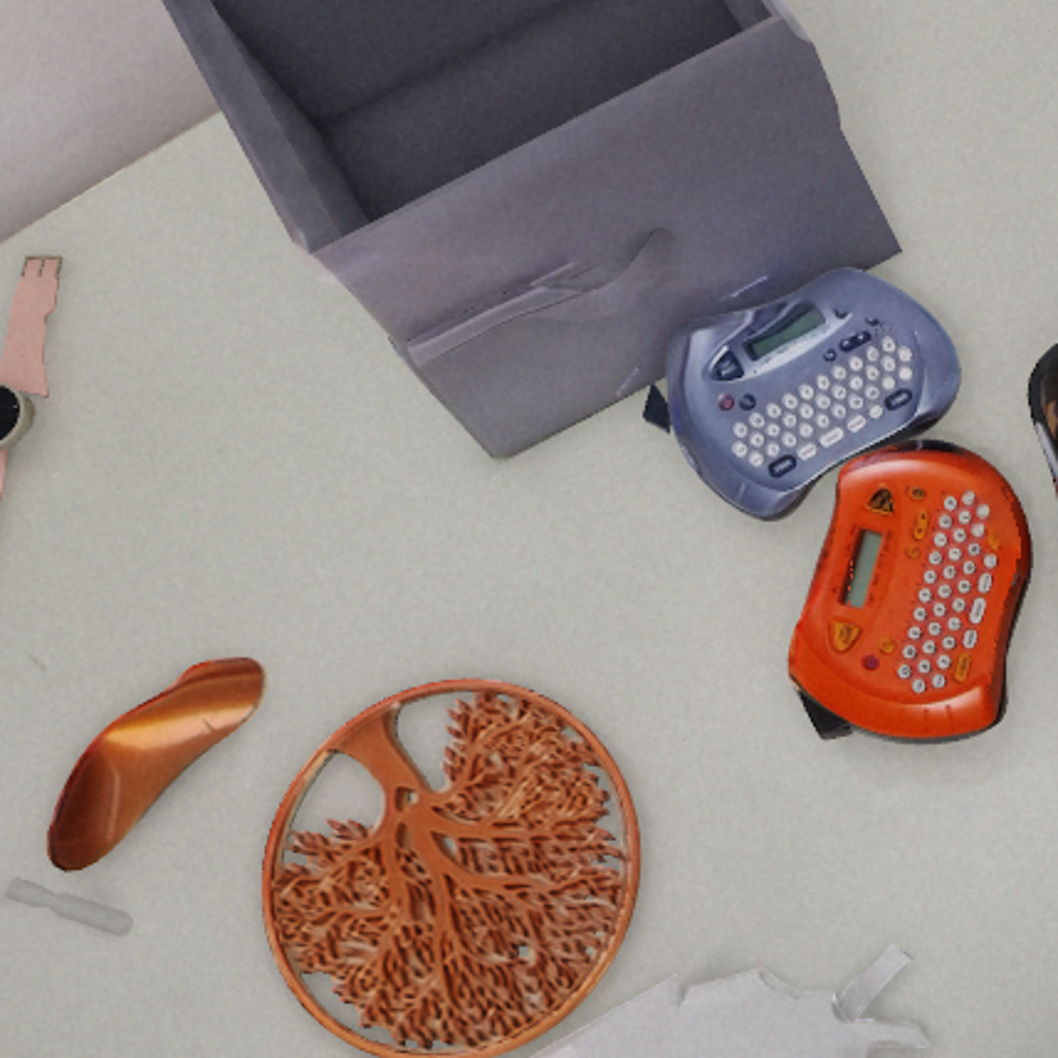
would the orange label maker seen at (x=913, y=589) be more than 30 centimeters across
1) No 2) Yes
1) No
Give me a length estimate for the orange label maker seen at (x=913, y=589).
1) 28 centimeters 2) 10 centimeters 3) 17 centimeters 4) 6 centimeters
3) 17 centimeters
